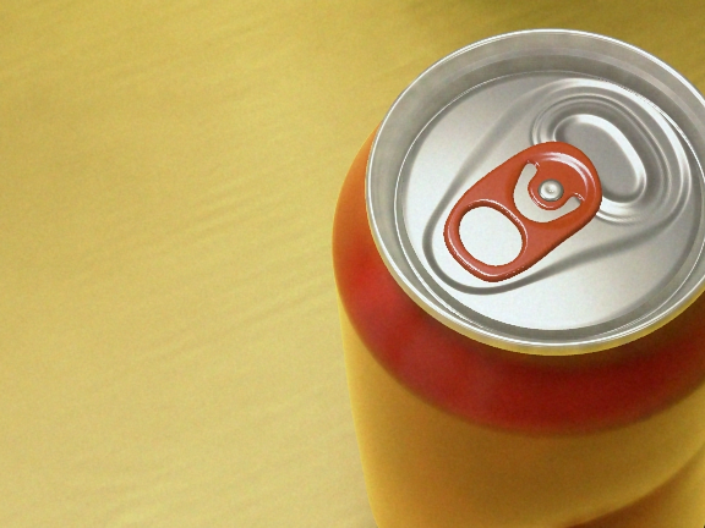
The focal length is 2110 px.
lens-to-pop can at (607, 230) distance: 30.3 cm
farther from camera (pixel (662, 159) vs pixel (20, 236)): pixel (20, 236)
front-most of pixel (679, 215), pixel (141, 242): pixel (679, 215)
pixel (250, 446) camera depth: 41.1 cm
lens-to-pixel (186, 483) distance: 40.9 cm
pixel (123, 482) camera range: 41.0 cm
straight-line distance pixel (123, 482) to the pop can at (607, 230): 14.2 cm
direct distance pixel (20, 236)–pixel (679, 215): 17.6 cm
